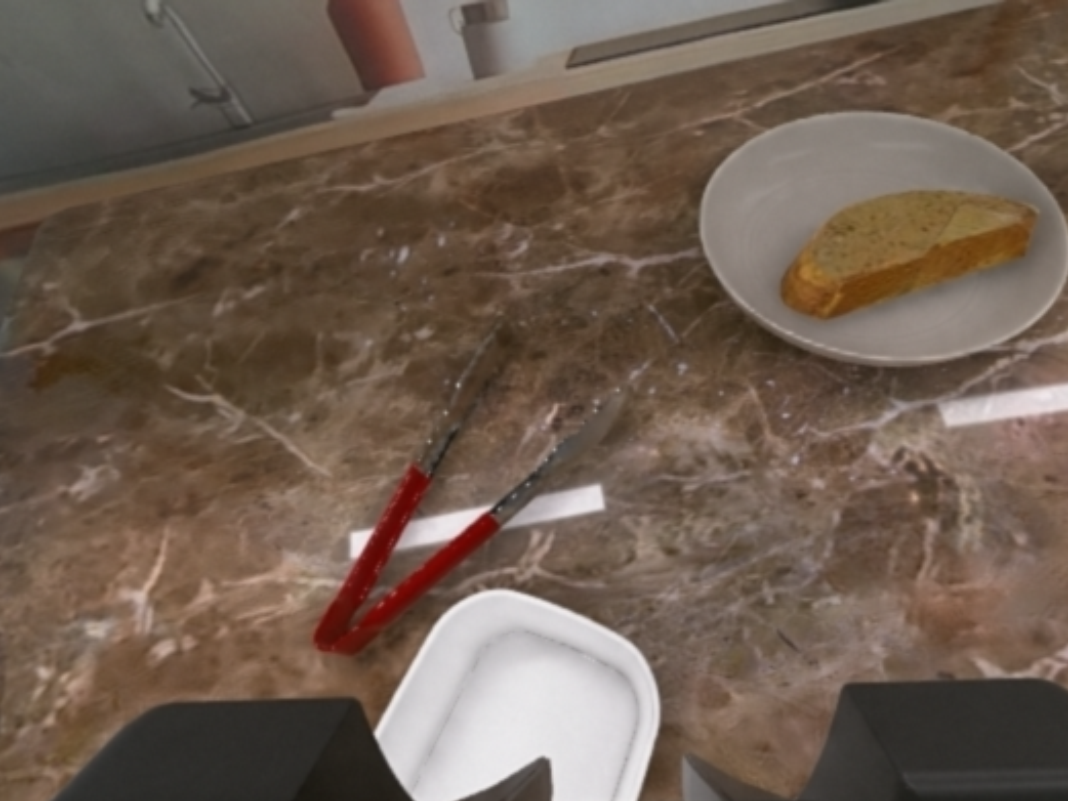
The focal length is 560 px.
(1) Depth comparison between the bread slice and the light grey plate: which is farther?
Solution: the light grey plate
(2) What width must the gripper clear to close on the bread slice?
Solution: approx. 7.3 centimeters
